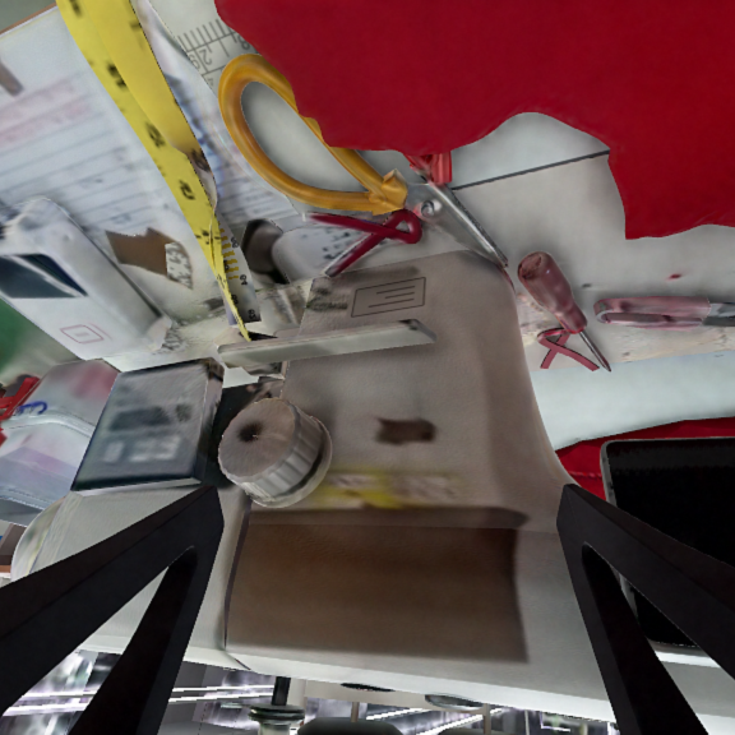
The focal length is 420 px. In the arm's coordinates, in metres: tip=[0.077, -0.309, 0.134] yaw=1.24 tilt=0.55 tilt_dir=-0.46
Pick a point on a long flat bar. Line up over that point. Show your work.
Long flat bar: at (273, 352)
Going straight down, the gripper lands at: (421, 167)
Error right in the picture ≈ -0.068 m
Error up in the picture ≈ -0.064 m
Picture right, in the arm's axes = (cos(yaw), sin(yaw)) = (cos(1.24), sin(1.24)) = (0.325, 0.946)
Picture up, in the arm's axes = (-sin(yaw), cos(yaw)) = (-0.946, 0.325)
Move = error right × picture right + error up × picture up = -0.068 × (0.325, 0.946) + (-0.064) × (-0.946, 0.325) = (0.038, -0.085) m
Target = tip + move = (0.077, -0.309) + (0.038, -0.085) = (0.115, -0.394) m
Distance to move = √(0.038² + (-0.085)²) = 0.093 m
Lined up before moving (within 0.02 m)? 0.093 ≥ 0.02, so no
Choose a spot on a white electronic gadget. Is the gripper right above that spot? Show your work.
White electronic gadget: at (38, 249)
Going straight down, the gripper lands at: (421, 167)
Error right in the picture ≈ -0.209 m
Error up in the picture ≈ -0.050 m
Picture right, in the arm's axes = (cos(yaw), sin(yaw)) = (cos(1.24), sin(1.24)) = (0.325, 0.946)
Picture up, in the arm's axes = (-sin(yaw), cos(yaw)) = (-0.946, 0.325)
Move = error right × picture right + error up × picture up = -0.209 × (0.325, 0.946) + (-0.050) × (-0.946, 0.325) = (-0.021, -0.214) m
Target = tip + move = (0.077, -0.309) + (-0.021, -0.214) = (0.056, -0.523) m
Distance to move = √((-0.021)² + (-0.214)²) = 0.215 m
Lined up (within 0.02 m)? 0.215 ≥ 0.02, so no
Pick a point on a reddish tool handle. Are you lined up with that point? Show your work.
Reddish tool handle: at (549, 277)
Going straight down, the gripper lands at: (421, 167)
Error right in the picture ≈ 0.076 m
Error up in the picture ≈ -0.053 m
Picture right, in the arm's axes = (cos(yaw), sin(yaw)) = (cos(1.24), sin(1.24)) = (0.325, 0.946)
Picture up, in the arm's axes = (-sin(yaw), cos(yaw)) = (-0.946, 0.325)
Move = error right × picture right + error up × picture up = 0.076 × (0.325, 0.946) + (-0.053) × (-0.946, 0.325) = (0.075, 0.055) m
Target = tip + move = (0.077, -0.309) + (0.075, 0.055) = (0.152, -0.254) m
Distance to move = √(0.075² + 0.055²) = 0.093 m
Lined up (within 0.02 m)? 0.093 ≥ 0.02, so no
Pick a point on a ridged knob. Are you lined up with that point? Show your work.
Ridged knob: at (286, 449)
Going straight down, the gripper lands at: (421, 167)
Error right in the picture ≈ -0.046 m
Error up in the picture ≈ -0.053 m
Picture right, in the arm's axes = (cos(yaw), sin(yaw)) = (cos(1.24), sin(1.24)) = (0.325, 0.946)
Picture up, in the arm's axes = (-sin(yaw), cos(yaw)) = (-0.946, 0.325)
Move = error right × picture right + error up × picture up = -0.046 × (0.325, 0.946) + (-0.053) × (-0.946, 0.325) = (0.035, -0.061) m
Target = tip + move = (0.077, -0.309) + (0.035, -0.061) = (0.112, -0.370) m
Distance to move = √(0.035² + (-0.061)²) = 0.070 m
Lined up (within 0.02 m)? 0.070 ≥ 0.02, so no
